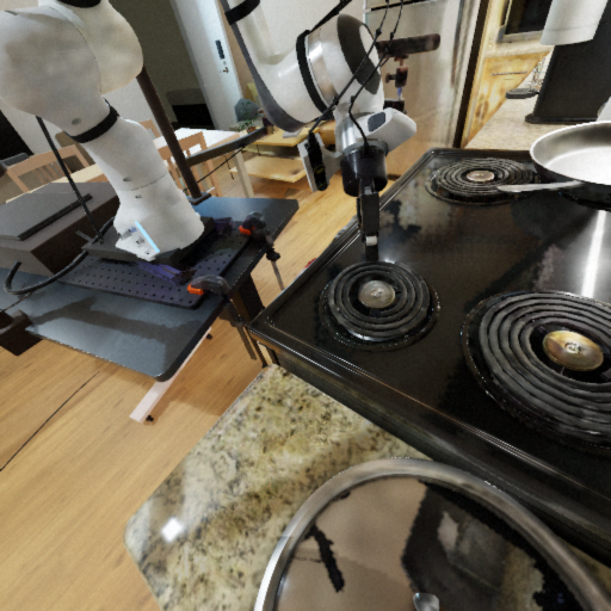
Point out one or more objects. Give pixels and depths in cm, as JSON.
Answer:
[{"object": "silver frying pan", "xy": [579, 172], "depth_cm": 56.7}, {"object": "burner", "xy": [377, 296], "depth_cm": 43.2}]

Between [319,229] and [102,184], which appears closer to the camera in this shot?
[102,184]

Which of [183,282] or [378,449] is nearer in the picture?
[378,449]

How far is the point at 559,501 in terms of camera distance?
0.241m

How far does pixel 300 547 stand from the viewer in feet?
0.970

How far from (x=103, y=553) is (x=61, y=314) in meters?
1.019

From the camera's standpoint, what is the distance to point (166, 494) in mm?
355

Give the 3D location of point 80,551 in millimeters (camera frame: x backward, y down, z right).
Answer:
(-1080, 933, -852)

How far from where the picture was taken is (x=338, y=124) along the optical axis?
1.561 ft

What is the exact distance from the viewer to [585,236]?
1.529 feet

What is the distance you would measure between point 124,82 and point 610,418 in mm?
824

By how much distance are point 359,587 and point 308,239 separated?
218.5cm

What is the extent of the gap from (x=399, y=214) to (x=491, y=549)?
55.2 centimetres

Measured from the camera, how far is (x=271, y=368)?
18.03 inches

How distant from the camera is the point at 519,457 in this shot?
10.44 inches

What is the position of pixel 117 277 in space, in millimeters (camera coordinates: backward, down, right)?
(-683, -67, -450)

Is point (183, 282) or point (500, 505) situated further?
point (183, 282)

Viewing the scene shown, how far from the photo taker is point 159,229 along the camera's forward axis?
1.981ft
